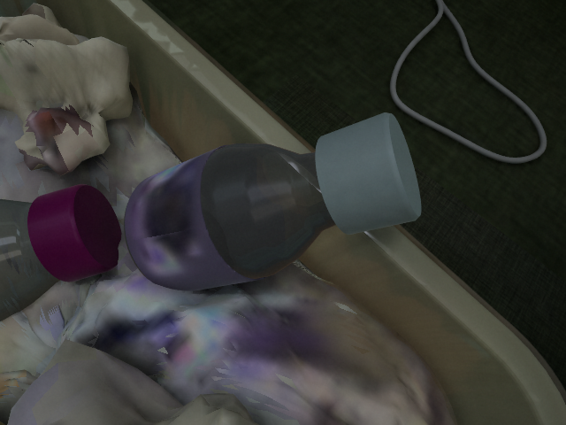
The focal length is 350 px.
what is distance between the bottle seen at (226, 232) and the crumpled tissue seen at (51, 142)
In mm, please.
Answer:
Approximately 86mm
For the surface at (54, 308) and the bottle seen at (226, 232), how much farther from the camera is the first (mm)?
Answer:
Approximately 26mm
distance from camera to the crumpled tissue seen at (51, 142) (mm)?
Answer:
Approximately 137mm
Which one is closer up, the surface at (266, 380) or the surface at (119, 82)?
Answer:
The surface at (266, 380)
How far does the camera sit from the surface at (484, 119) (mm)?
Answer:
Approximately 681mm
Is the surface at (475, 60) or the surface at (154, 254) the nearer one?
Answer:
The surface at (154, 254)
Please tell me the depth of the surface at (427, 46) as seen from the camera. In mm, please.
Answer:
Approximately 736mm
